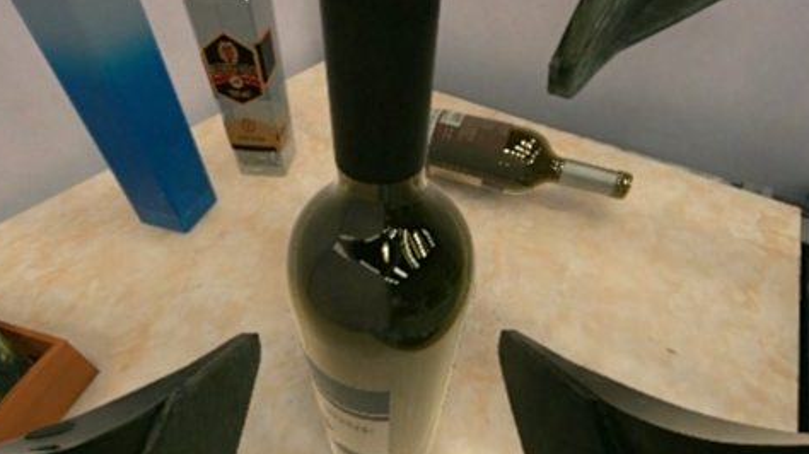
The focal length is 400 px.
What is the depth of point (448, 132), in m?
0.441
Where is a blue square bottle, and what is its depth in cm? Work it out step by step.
Location: (106, 55)
Edges: (46, 60), (141, 4)
Apparent size = sqrt((141 - 46)^2 + (60 - 4)^2) = 110 px
Physical size: about 8.2 cm
Depth = focal length * physical size / apparent size = 400 * 8.2 / 110 = 29.8 cm
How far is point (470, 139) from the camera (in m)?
0.434
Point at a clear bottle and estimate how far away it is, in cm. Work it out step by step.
Location: (244, 7)
Edges: (196, 44), (278, 31)
Apparent size = sqrt((278 - 196)^2 + (44 - 31)^2) = 83 px
Physical size: about 8.0 cm
Depth = focal length * physical size / apparent size = 400 * 8.0 / 83 = 38.6 cm
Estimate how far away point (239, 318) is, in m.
0.354
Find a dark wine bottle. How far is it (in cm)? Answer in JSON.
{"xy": [389, 337], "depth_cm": 13.1}
